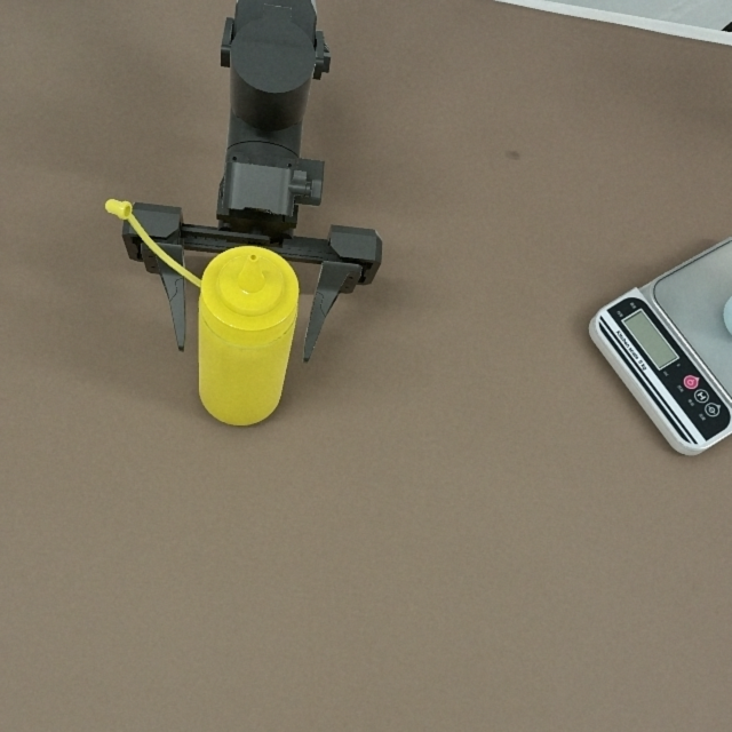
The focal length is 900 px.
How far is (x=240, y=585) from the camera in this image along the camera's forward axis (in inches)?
25.92

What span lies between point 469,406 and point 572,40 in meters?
0.45

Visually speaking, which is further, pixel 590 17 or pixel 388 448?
pixel 590 17

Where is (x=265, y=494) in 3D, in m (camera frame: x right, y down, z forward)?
(-0.077, 0.099, 0.691)

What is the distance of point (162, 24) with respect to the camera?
2.855 feet

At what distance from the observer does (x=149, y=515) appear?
66.9 centimetres

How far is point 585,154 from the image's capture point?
2.918ft

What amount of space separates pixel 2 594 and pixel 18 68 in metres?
0.48

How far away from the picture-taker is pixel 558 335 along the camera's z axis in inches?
31.37

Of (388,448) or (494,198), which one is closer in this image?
(388,448)

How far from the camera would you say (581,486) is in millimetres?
738

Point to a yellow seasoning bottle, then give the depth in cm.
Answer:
(235, 373), 61.6 cm

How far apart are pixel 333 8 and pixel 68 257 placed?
0.39 meters

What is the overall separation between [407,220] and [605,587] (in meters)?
0.36

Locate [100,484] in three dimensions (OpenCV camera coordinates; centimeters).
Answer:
(-19.9, 8.9, 67.3)

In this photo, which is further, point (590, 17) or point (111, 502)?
point (590, 17)

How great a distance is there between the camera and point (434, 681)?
651 mm

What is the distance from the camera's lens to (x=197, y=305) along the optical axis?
751mm
